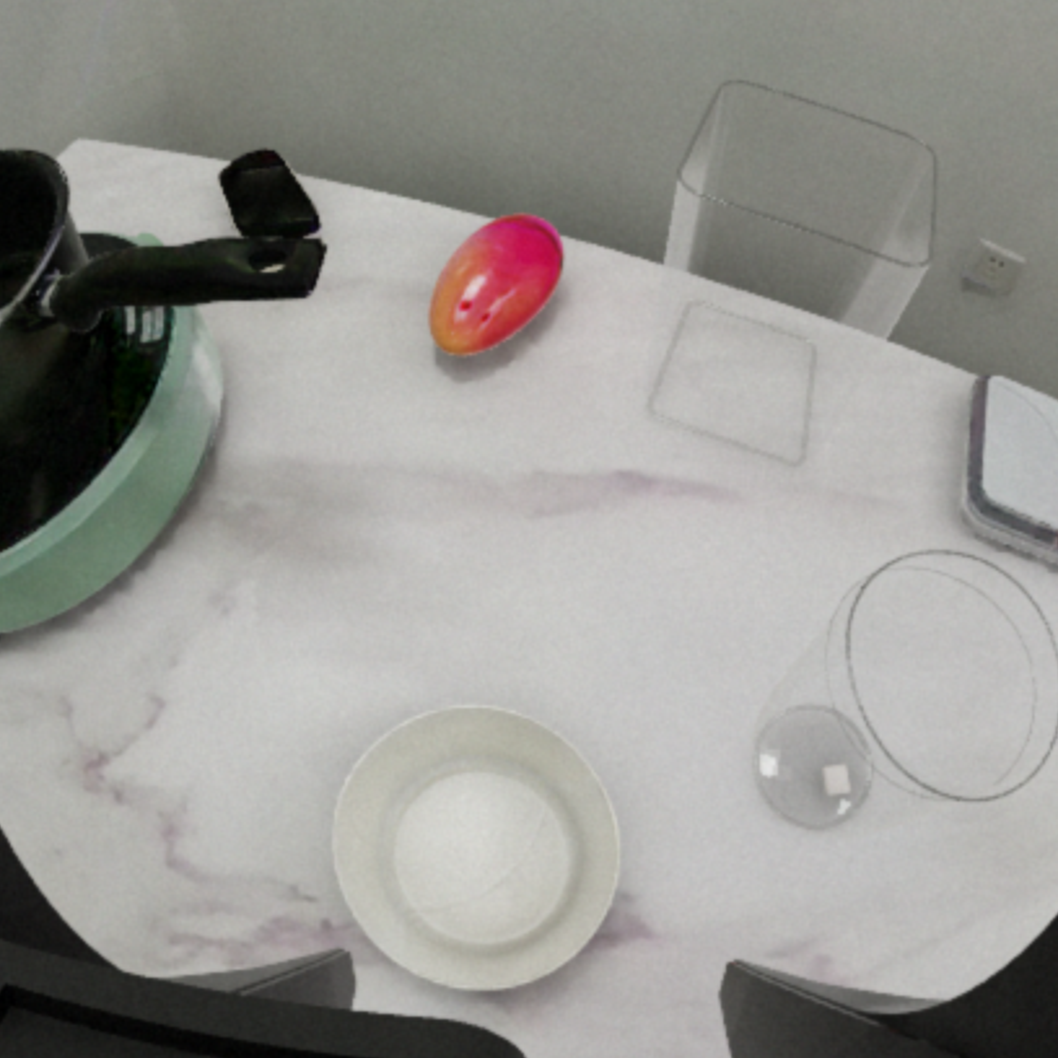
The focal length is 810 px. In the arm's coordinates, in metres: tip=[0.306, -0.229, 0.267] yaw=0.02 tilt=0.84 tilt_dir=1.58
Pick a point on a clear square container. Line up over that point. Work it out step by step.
Clear square container: pixel (748, 366)
Where the gripper would land: (530, 957)
Gap right in the picture ≈ 0.099 m
Gap up in the picture ≈ 0.273 m
Picture right, in the arm's axes = (cos(yaw), sin(yaw)) = (cos(0.02), sin(0.02)) = (1.000, 0.020)
Picture up, in the arm's axes = (-sin(yaw), cos(yaw)) = (-0.020, 1.000)
Move = gap right × picture right + gap up × picture up = 0.099 × (1.000, 0.020) + 0.273 × (-0.020, 1.000) = (0.094, 0.275) m
Goal = tip + move = (0.306, -0.229) + (0.094, 0.275) = (0.400, 0.046) m
Length of the move = √(0.094² + 0.275²) = 0.291 m
Lined up before moving (within 0.02 m)? 0.291 ≥ 0.02, so no
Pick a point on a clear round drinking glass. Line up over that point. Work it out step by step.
Clear round drinking glass: pixel (981, 696)
Where the gripper would land: (530, 957)
Gap right in the picture ≈ 0.178 m
Gap up in the picture ≈ 0.094 m
Picture right, in the arm's axes = (cos(yaw), sin(yaw)) = (cos(0.02), sin(0.02)) = (1.000, 0.020)
Picture up, in the arm's axes = (-sin(yaw), cos(yaw)) = (-0.020, 1.000)
Move = gap right × picture right + gap up × picture up = 0.178 × (1.000, 0.020) + 0.094 × (-0.020, 1.000) = (0.176, 0.098) m
Goal = tip + move = (0.306, -0.229) + (0.176, 0.098) = (0.482, -0.131) m
Length of the move = √(0.176² + 0.098²) = 0.201 m
Lined up before moving (within 0.02 m)? 0.201 ≥ 0.02, so no
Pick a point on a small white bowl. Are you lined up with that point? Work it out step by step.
Small white bowl: pixel (460, 794)
Where the gripper would land: (530, 957)
Gap right in the picture ≈ -0.035 m
Gap up in the picture ≈ 0.074 m
Picture right, in the arm's axes = (cos(yaw), sin(yaw)) = (cos(0.02), sin(0.02)) = (1.000, 0.020)
Picture up, in the arm's axes = (-sin(yaw), cos(yaw)) = (-0.020, 1.000)
Move = gap right × picture right + gap up × picture up = -0.035 × (1.000, 0.020) + 0.074 × (-0.020, 1.000) = (-0.036, 0.073) m
Goal = tip + move = (0.306, -0.229) + (-0.036, 0.073) = (0.270, -0.156) m
Length of the move = √((-0.036)² + 0.073²) = 0.081 m
Lined up (within 0.02 m)? 0.081 ≥ 0.02, so no
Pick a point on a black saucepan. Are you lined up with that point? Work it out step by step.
Black saucepan: pixel (45, 317)
Where the gripper would land: (530, 957)
Gap right in the picture ≈ -0.248 m
Gap up in the picture ≈ 0.253 m
Picture right, in the arm's axes = (cos(yaw), sin(yaw)) = (cos(0.02), sin(0.02)) = (1.000, 0.020)
Picture up, in the arm's axes = (-sin(yaw), cos(yaw)) = (-0.020, 1.000)
Move = gap right × picture right + gap up × picture up = -0.248 × (1.000, 0.020) + 0.253 × (-0.020, 1.000) = (-0.253, 0.248) m
Goal = tip + move = (0.306, -0.229) + (-0.253, 0.248) = (0.053, 0.019) m
Length of the move = √((-0.253)² + 0.248²) = 0.354 m
Lined up (within 0.02 m)? 0.354 ≥ 0.02, so no
